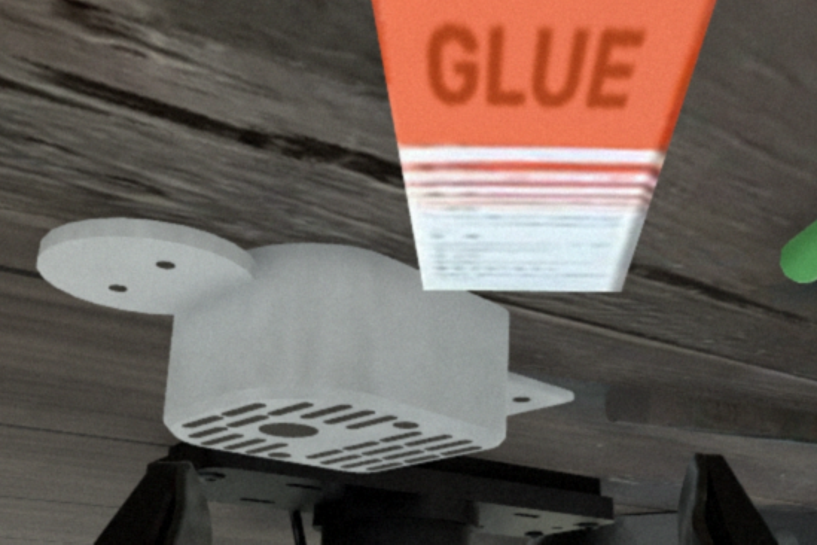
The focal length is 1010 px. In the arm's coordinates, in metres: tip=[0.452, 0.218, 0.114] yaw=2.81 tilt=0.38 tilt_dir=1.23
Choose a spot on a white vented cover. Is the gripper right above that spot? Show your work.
White vented cover: at (328, 346)
Spot straight below the gripper: (455, 152)
Gap right in the picture ≈ -0.029 m
Gap up in the picture ≈ -0.080 m
Picture right, in the arm's axes = (cos(yaw), sin(yaw)) = (cos(2.81), sin(2.81)) = (-0.946, 0.326)
Picture up, in the arm's axes = (-sin(yaw), cos(yaw)) = (-0.326, -0.946)
Move = gap right * picture right + gap up * picture up = -0.029 * (-0.946, 0.326) + (-0.080) * (-0.326, -0.946) = (0.054, 0.066) m
Target = tip + move = (0.452, 0.218) + (0.054, 0.066) = (0.506, 0.284) m
Length of the move = sqrt(0.054^2 + 0.066^2) = 0.085 m
Lined up (within 0.02 m)? 0.085 >= 0.02, so no
